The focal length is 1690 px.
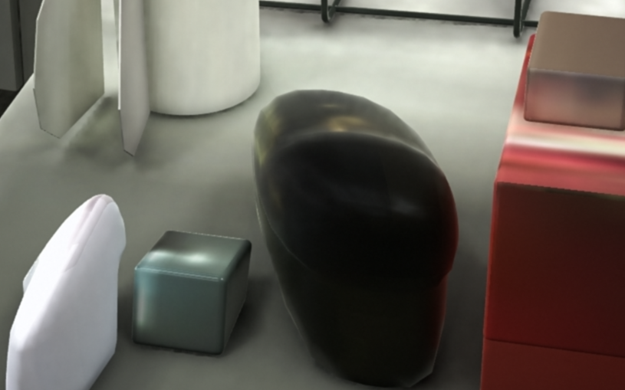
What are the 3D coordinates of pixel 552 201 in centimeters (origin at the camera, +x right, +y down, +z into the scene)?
(6.6, 0.2, 46.3)

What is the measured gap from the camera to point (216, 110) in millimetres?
652

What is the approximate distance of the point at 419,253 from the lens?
0.480 meters

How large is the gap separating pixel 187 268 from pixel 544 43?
0.429 ft

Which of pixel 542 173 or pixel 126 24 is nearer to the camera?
pixel 542 173

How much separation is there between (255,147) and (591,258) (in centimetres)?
13.1

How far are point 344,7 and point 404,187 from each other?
0.255m

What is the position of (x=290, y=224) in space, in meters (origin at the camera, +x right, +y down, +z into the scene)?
(-0.007, 0.009, 0.501)

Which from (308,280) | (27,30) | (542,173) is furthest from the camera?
(27,30)

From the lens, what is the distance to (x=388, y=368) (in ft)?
1.665

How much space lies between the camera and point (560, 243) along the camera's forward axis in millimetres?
468

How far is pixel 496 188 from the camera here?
1.525 feet

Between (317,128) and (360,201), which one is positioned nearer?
(360,201)

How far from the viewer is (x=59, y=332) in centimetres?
48.5

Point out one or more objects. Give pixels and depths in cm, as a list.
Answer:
- paper roll (167,27): 63.0 cm
- wire basket (328,17): 70.7 cm
- dark teal-grey cube (185,275): 52.5 cm
- block (591,87): 48.0 cm

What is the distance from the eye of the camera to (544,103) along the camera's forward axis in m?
0.485

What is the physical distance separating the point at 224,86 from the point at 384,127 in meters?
0.146

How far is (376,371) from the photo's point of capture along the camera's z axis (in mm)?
510
